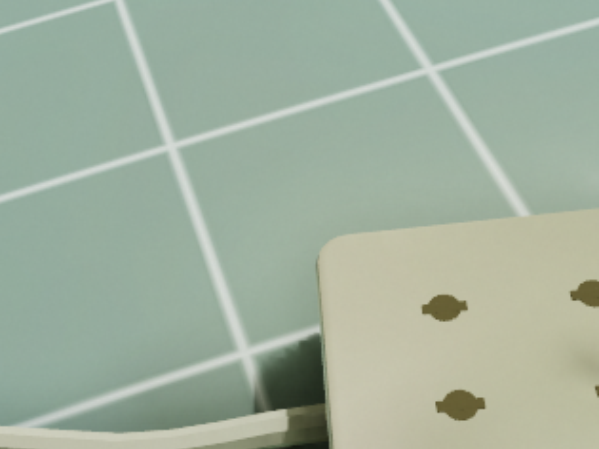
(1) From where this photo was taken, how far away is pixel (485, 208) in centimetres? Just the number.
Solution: 19.5
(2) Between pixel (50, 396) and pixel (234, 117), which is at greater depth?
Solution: pixel (234, 117)
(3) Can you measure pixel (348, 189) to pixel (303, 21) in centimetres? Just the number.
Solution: 5.5
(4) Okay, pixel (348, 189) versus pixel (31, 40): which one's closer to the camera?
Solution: pixel (348, 189)
